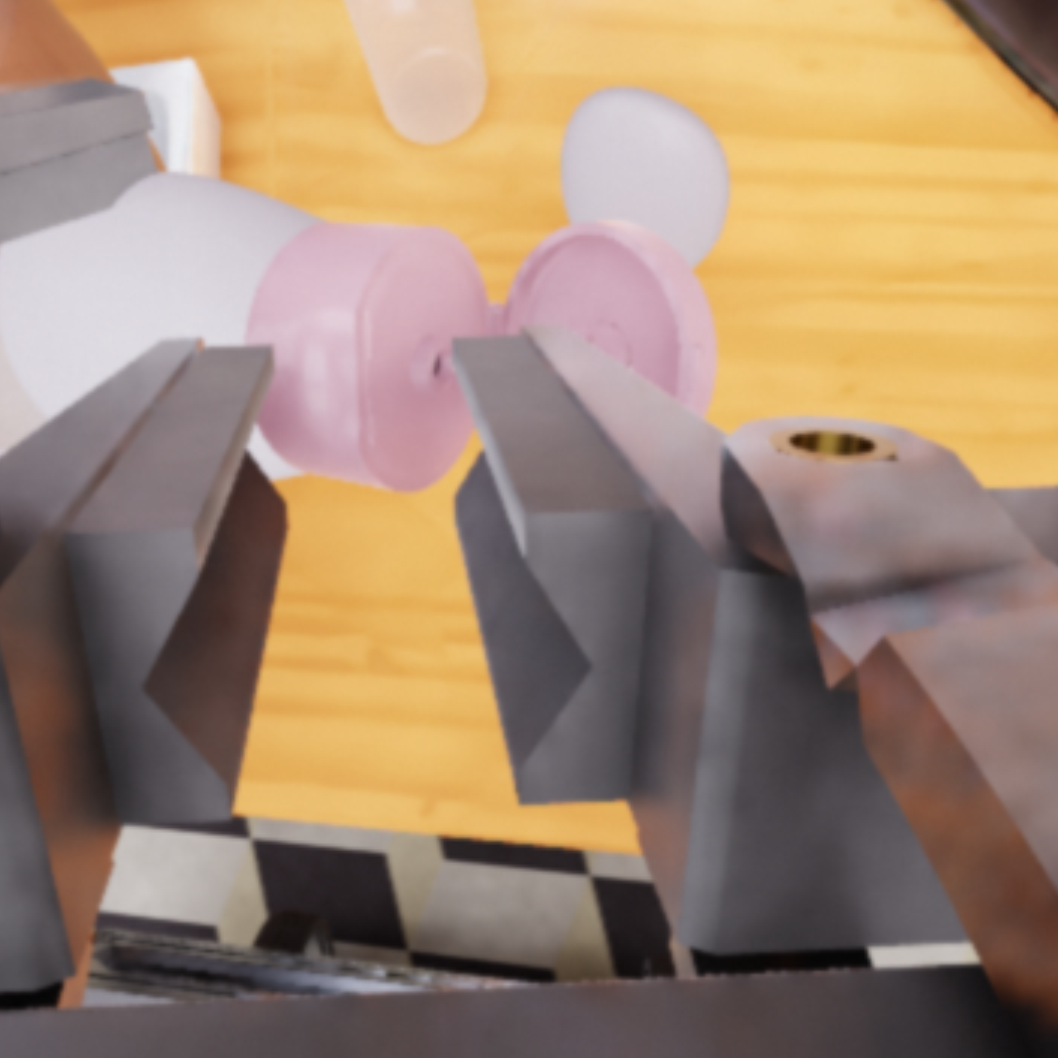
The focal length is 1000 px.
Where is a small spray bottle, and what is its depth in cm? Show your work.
Location: (411, 70)
Endpoints: (361, 49), (475, 23)
Size in pixels = sqrt((475 - 361)**2 + (49 - 23)**2) = 117 px
Actual size ~ 3.1 cm
Depth = focal length * actual size / size in pixels = 1000 * 3.1 / 117 = 26.5 cm
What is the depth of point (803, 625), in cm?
4.8
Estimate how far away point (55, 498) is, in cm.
6.1
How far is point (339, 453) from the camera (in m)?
0.116
